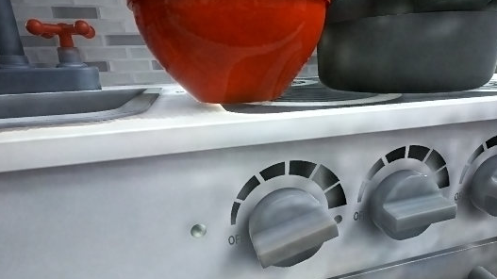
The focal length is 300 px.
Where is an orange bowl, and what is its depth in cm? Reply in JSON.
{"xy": [274, 23], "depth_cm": 13.0}
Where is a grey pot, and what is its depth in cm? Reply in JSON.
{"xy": [456, 55], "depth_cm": 16.1}
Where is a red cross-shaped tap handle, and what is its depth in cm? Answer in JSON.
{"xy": [85, 29], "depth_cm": 26.2}
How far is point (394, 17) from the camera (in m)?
0.159
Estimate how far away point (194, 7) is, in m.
0.122
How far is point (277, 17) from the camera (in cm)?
12.9
